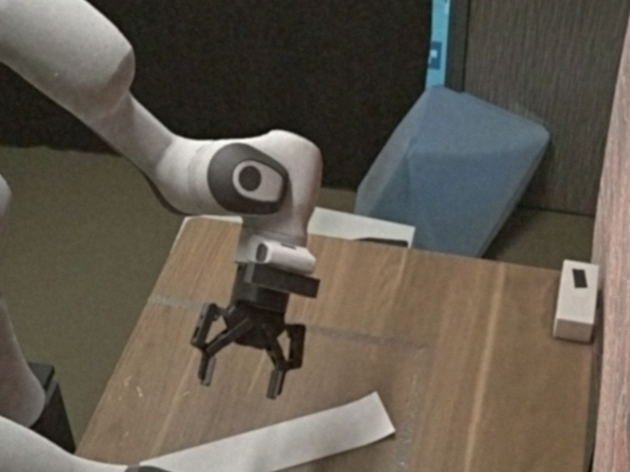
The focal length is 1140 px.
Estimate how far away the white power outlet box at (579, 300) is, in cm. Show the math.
Actual span ~ 6.2 cm
Edge pixels: (558, 298), (596, 303)
Apparent span = sqrt((596 - 558)**2 + (303 - 298)**2) = 38 px
Depth = focal length * actual span / apparent span = 1140 * 6.2 / 38 = 186.0 cm
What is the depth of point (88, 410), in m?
2.789
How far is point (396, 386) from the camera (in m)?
1.757
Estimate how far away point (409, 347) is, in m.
1.817
